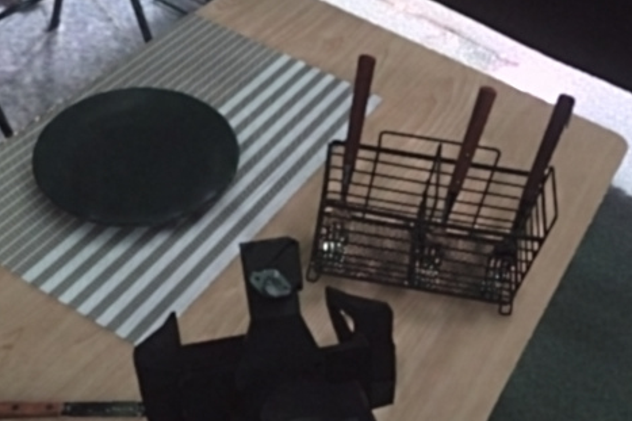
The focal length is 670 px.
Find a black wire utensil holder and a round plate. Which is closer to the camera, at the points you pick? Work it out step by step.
Black wire utensil holder: at (421, 221), depth ≈ 57.9 cm
Round plate: at (163, 148), depth ≈ 75.6 cm
Depths: 57.9 < 75.6
Answer: black wire utensil holder
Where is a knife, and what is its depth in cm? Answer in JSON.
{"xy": [19, 408], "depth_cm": 55.9}
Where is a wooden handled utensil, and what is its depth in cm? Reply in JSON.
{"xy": [468, 144], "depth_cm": 59.3}
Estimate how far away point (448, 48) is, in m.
1.994
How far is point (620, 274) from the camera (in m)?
1.560
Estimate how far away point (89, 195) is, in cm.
70.2
